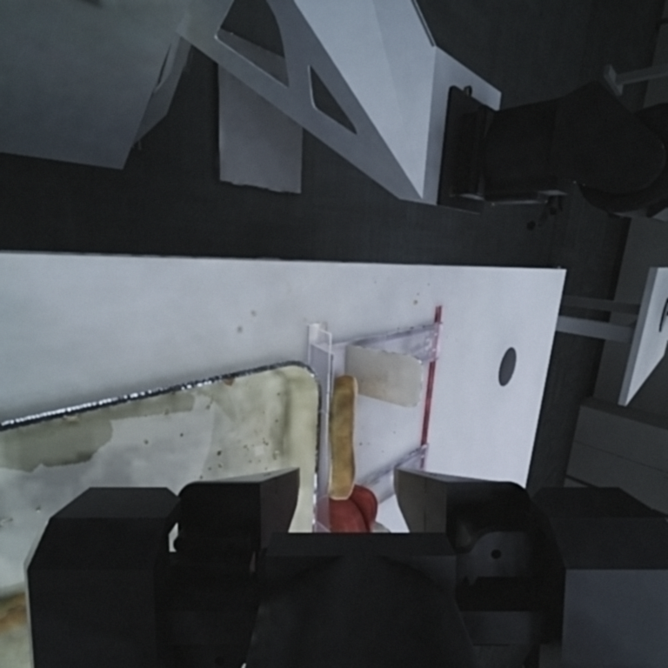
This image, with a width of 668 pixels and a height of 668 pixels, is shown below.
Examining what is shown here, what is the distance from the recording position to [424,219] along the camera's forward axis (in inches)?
64.66

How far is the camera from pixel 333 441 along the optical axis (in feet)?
0.78

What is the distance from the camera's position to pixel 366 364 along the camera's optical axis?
29.2cm

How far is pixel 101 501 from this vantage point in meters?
0.12

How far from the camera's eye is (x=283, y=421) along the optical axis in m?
0.27

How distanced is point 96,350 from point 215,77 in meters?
0.97

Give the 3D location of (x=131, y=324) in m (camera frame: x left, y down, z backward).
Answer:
(0.100, -0.005, -0.191)

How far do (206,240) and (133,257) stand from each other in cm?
85.8

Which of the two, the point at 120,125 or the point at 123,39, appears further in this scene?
the point at 120,125

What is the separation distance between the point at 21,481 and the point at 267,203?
1021 millimetres

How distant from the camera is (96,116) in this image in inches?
18.22

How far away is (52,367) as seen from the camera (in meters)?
0.17

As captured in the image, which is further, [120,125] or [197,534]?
[120,125]

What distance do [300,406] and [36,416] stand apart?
0.495 ft

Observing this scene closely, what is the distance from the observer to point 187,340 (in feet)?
0.70

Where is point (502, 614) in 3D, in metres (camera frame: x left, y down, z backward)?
(-0.048, 0.079, -0.109)

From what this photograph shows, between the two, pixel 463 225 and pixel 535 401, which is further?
pixel 463 225

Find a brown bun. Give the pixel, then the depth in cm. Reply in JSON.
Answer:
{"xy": [337, 488], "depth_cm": 24.4}

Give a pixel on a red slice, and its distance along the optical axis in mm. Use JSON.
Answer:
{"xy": [370, 506], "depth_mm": 284}
